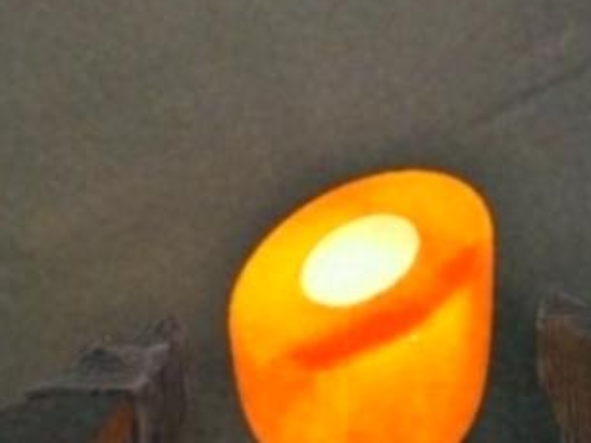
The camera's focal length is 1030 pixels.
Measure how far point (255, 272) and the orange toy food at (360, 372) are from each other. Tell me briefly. Around 2.6 cm.
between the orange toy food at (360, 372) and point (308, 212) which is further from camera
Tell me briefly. Probably point (308, 212).
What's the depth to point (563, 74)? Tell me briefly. It's about 15.2 cm away.
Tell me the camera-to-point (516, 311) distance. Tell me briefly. Maybe 15.9 cm.
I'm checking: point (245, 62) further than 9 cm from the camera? Yes
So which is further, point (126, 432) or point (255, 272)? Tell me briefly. Point (255, 272), by depth.
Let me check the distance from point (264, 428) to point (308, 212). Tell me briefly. That's roughly 3.2 cm.
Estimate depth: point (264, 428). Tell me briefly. About 13.5 cm from the camera.
